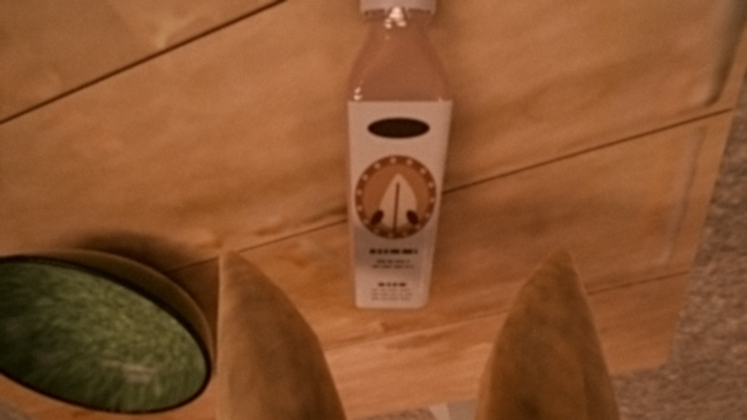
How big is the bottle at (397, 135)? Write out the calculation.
Physical span ≈ 17.8 cm
Edges: (397, 7), (397, 310)
Apparent span = 310 − 7 = 303 px
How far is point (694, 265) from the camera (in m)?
0.829
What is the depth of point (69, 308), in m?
0.269
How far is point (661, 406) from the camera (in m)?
1.197
